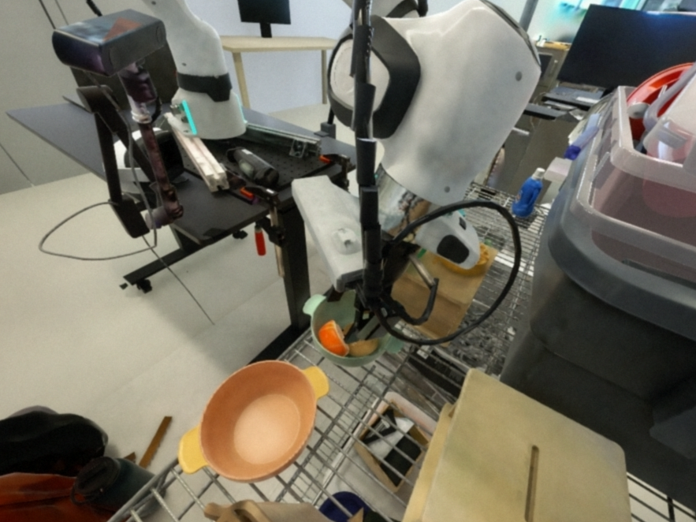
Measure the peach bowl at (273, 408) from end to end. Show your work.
True size ≈ 12.1 cm
Opposite edges: (213, 393), (301, 454)
Size in the image = √((301 − 213)² + (454 − 393)²) = 107 px
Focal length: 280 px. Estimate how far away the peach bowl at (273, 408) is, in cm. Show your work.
Distance from the camera = focal length × true size / size in the image = 280 × 12.1 / 107 = 31.7 cm
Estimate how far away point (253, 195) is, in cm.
61.5
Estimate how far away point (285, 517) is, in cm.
16.1
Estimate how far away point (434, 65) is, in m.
0.204
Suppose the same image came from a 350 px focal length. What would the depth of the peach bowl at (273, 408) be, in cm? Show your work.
Distance from the camera = focal length × true size / size in the image = 350 × 12.1 / 107 = 39.6 cm
